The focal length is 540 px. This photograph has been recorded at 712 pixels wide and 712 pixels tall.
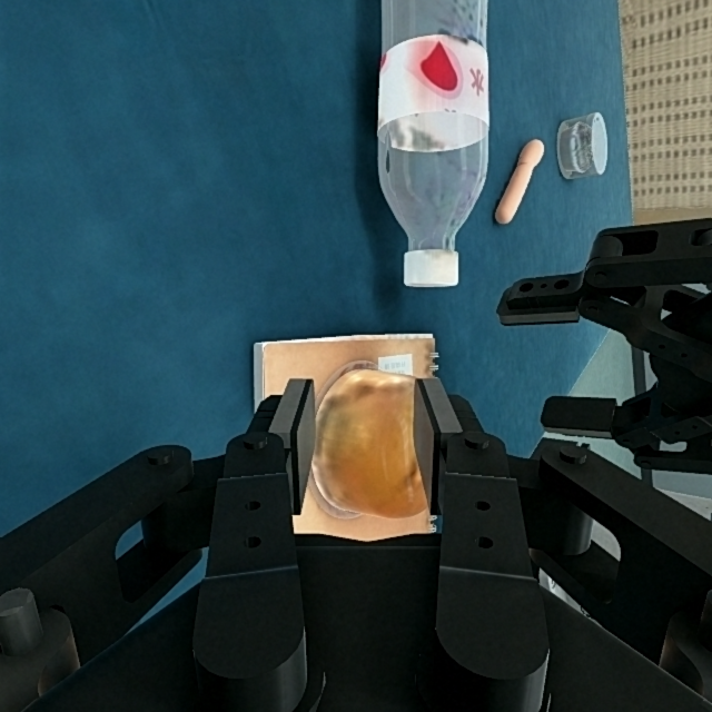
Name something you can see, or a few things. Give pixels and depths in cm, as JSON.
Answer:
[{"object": "peach stick", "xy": [531, 150], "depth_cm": 46.9}, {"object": "clear round container", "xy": [574, 158], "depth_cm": 54.5}, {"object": "clear plastic bottle", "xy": [441, 58], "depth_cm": 27.4}]

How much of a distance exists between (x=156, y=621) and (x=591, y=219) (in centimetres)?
69.5

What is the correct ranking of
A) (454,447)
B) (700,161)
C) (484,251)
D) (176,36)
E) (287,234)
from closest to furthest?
(454,447)
(176,36)
(287,234)
(484,251)
(700,161)

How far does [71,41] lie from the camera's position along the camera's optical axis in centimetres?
18.2

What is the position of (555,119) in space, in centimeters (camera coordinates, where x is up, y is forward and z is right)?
(24.1, 54.9, 20.4)

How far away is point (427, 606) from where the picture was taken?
0.073m

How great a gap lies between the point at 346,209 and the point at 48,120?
0.503 ft

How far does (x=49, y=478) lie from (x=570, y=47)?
0.636 metres

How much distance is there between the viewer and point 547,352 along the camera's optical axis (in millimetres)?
553

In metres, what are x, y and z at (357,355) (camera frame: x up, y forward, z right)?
(0.000, 0.296, 0.001)

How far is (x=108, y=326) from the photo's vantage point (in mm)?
195

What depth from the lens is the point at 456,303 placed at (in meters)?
0.398

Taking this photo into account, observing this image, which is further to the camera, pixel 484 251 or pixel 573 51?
pixel 573 51

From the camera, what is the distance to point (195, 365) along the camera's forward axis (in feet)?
0.735

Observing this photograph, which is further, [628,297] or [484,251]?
[484,251]

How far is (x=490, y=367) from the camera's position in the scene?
44.7cm

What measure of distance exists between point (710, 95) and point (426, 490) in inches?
36.27

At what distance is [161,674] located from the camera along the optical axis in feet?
0.208
